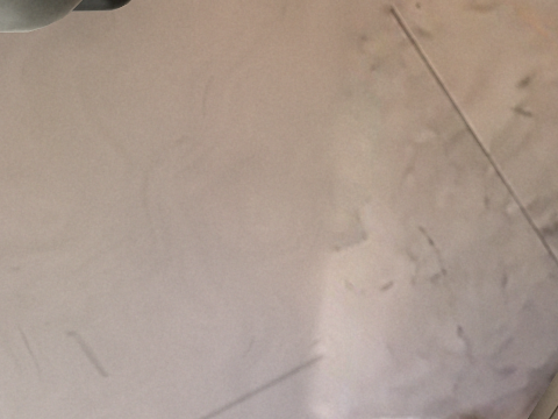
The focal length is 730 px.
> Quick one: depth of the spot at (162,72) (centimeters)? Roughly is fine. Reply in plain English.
Close to 55 centimetres.
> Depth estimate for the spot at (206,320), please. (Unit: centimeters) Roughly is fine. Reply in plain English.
Depth: 66 centimetres.
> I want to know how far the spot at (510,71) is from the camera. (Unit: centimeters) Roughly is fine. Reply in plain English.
Estimated at 54 centimetres.
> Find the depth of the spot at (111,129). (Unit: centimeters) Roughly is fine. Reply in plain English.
It's about 58 centimetres away.
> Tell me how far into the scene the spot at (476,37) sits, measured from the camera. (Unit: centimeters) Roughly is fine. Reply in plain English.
The camera is 53 centimetres from the spot at (476,37).
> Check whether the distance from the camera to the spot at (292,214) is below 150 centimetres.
yes
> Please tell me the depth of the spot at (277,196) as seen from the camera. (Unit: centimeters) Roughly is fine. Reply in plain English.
Somewhere near 60 centimetres.
